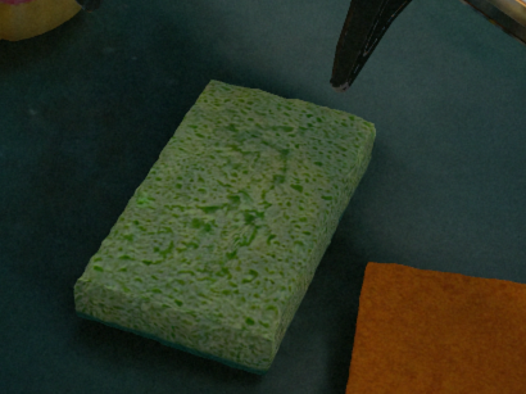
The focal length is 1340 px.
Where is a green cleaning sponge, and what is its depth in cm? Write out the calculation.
Pixel: (271, 176)
Edge pixels: (143, 179), (317, 265)
Size in the image = √((317 − 143)² + (265 − 179)²) = 194 px
True size ≈ 7.0 cm
Distance from the camera = focal length × true size ÷ size in the image = 1340 × 7.0 ÷ 194 = 48.4 cm
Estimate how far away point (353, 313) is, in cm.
45.9
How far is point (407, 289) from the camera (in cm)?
44.1
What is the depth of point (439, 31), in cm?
58.0
